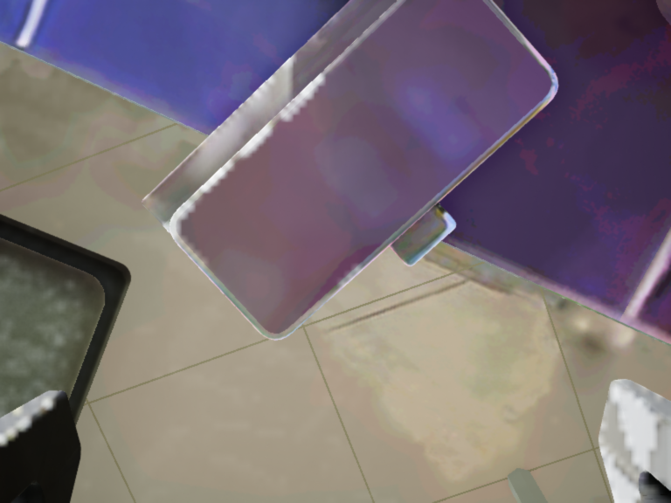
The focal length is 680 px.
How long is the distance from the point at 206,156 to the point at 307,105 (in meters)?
0.051

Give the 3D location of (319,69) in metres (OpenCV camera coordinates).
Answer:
(-0.007, -0.078, 0.291)

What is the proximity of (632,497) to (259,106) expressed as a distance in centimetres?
22.9

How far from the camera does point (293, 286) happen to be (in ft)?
0.956

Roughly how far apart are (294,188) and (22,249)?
0.745 meters

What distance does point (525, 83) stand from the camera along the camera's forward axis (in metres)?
0.276

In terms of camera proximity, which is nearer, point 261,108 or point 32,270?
point 261,108

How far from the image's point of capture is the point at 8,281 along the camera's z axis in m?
0.875

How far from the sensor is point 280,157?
0.286 meters

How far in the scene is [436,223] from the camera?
29.4cm

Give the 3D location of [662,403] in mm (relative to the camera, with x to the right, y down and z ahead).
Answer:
(47, 22, 98)

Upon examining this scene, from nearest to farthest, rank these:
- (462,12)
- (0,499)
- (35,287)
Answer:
(0,499) → (462,12) → (35,287)

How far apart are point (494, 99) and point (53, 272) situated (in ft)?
2.494

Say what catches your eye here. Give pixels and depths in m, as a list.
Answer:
- rounded rectangular slab (293, 148): 0.285 m

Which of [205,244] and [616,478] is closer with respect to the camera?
[616,478]

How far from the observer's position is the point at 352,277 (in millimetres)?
290

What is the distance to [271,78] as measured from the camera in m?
0.292

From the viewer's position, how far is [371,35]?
0.278 meters
